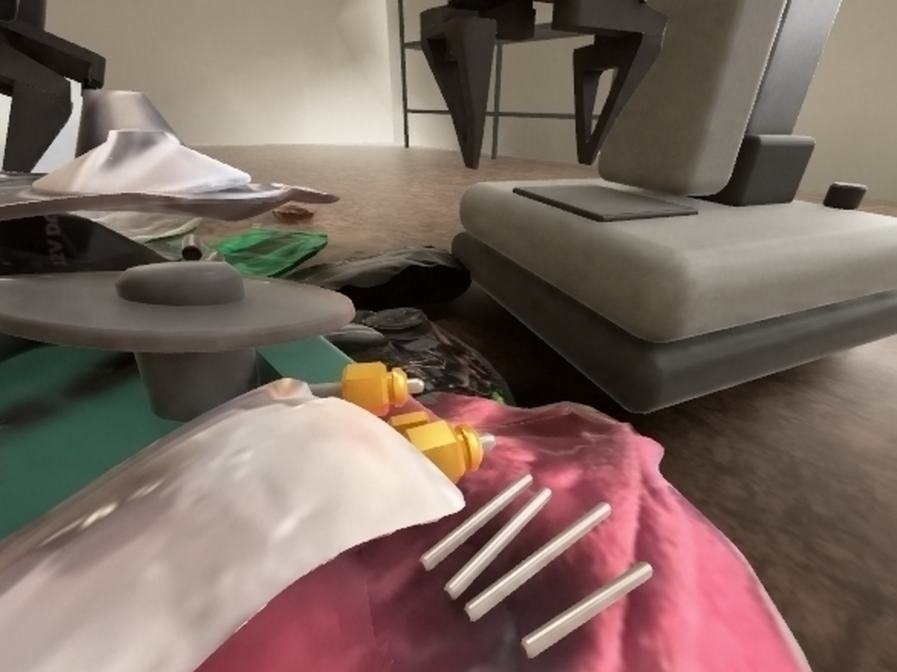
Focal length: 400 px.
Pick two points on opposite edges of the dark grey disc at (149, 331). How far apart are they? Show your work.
True size: about 5.7 cm
Edge pixels: (144, 265), (156, 416)
Size in the image = sqrt((156 - 144)^2 + (416 - 265)^2) = 151 px
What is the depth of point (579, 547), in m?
0.10
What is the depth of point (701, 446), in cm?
42.7
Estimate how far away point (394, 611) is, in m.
0.08
